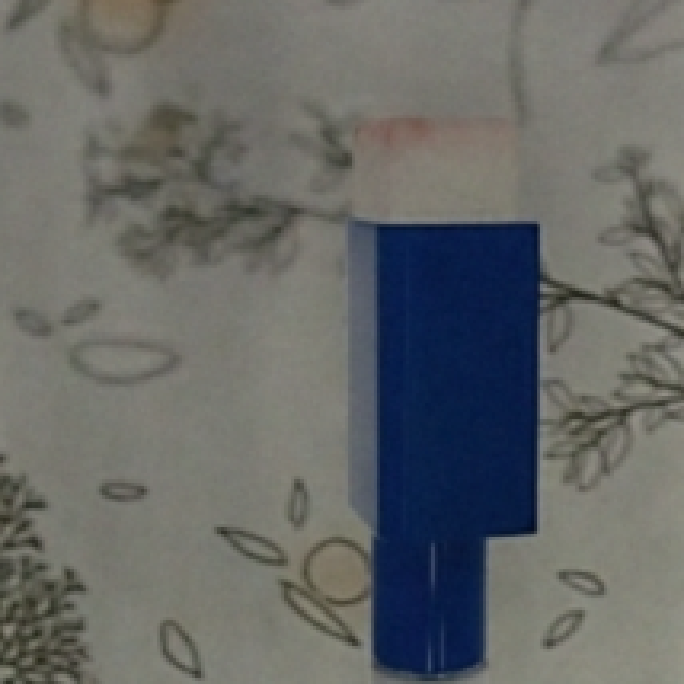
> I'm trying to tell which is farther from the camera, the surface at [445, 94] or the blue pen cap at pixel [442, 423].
The surface at [445, 94]
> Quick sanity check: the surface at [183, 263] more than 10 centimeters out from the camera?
Yes
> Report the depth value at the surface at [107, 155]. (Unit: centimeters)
Around 15.0 centimeters
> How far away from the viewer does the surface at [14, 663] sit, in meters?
Around 0.160 meters
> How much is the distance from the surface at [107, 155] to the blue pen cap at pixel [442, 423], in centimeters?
Around 6.4 centimeters
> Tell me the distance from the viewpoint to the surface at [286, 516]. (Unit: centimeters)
Around 15.4 centimeters
